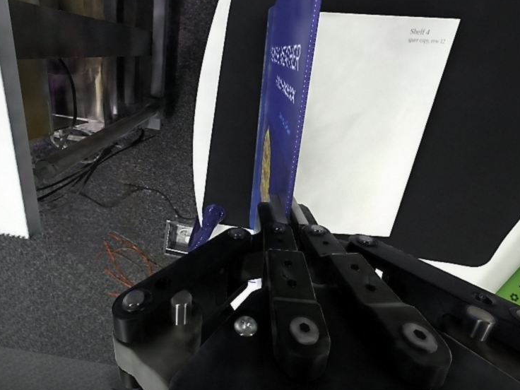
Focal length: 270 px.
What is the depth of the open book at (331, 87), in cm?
29.7
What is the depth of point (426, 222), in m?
0.379
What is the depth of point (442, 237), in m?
0.386
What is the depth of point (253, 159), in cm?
36.2
